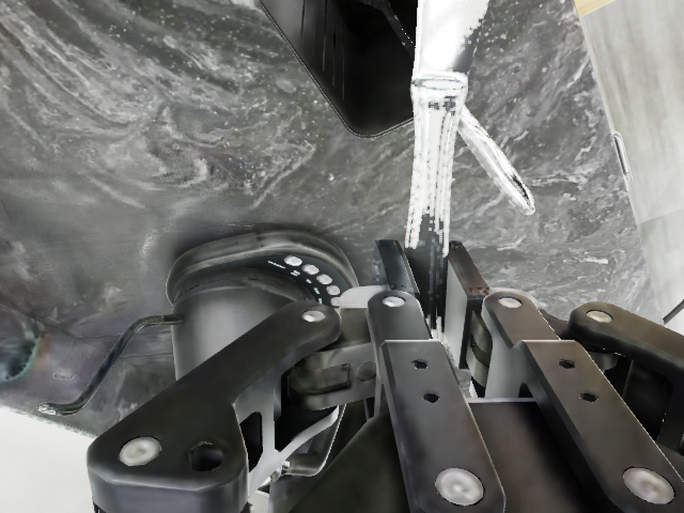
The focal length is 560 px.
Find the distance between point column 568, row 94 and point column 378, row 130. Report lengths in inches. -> 7.7 in
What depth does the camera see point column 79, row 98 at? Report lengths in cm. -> 39.2 cm
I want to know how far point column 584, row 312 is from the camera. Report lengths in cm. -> 12.3 cm
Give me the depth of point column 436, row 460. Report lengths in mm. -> 75 mm
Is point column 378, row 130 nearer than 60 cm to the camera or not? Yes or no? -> Yes
